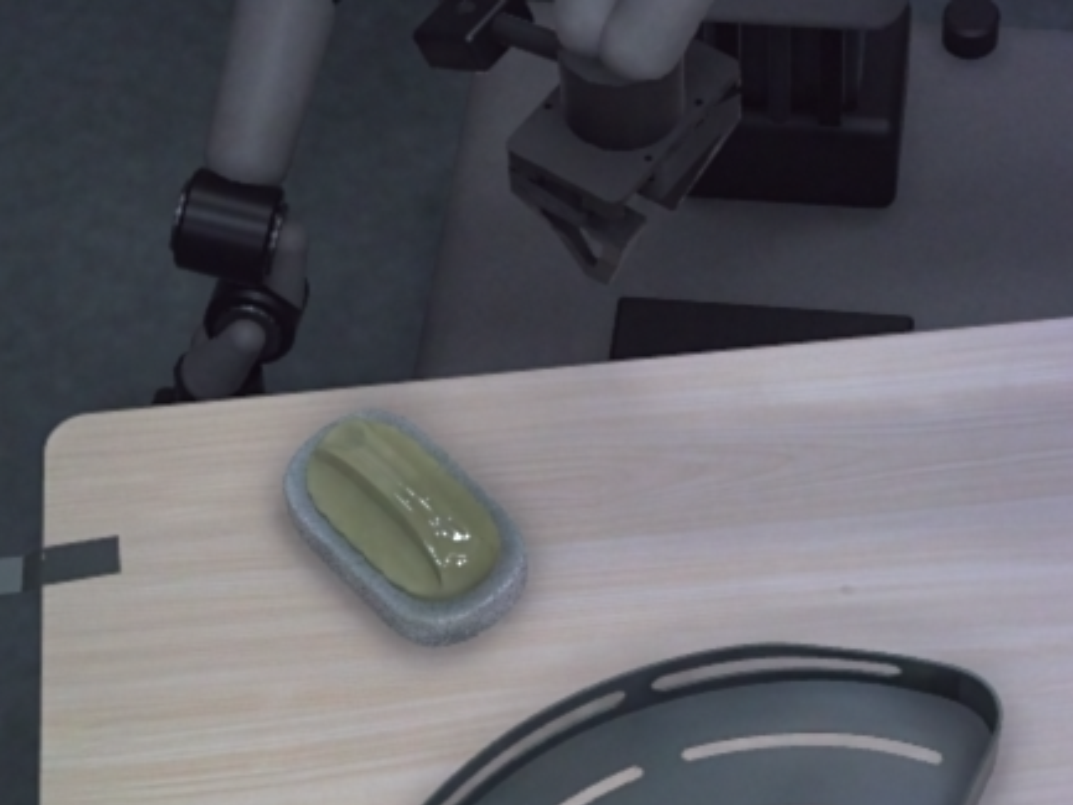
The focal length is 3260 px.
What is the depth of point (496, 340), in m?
2.204
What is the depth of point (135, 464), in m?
1.651
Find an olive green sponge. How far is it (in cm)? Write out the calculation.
Position in the image: (363, 531)
Edge pixels: (313, 436), (497, 620)
Span in pixels = √((497 - 313)² + (620 - 436)²) = 260 px
True span ≈ 13.0 cm
Depth = focal length × true span / span in pixels = 3260 × 13.0 / 260 = 163.0 cm
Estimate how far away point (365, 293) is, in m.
2.506
